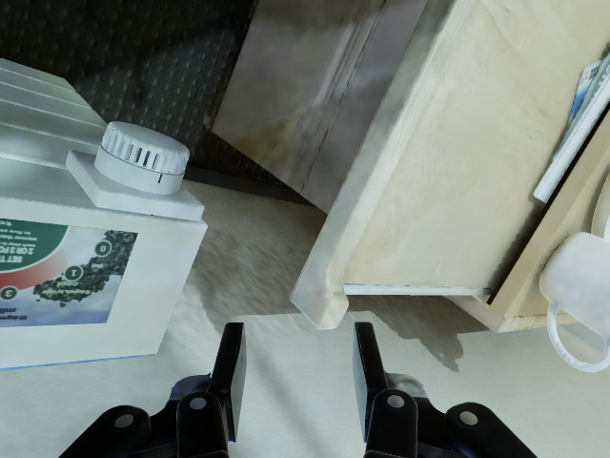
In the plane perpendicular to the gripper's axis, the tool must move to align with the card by 0.261 metres right and 0.086 metres up.
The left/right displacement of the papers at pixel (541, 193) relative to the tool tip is 0.242 metres right.
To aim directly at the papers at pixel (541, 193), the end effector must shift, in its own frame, down.
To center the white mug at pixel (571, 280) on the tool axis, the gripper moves 0.264 metres right and 0.107 metres down.
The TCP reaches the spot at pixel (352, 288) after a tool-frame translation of 0.038 metres right, 0.063 metres down and 0.150 metres forward.
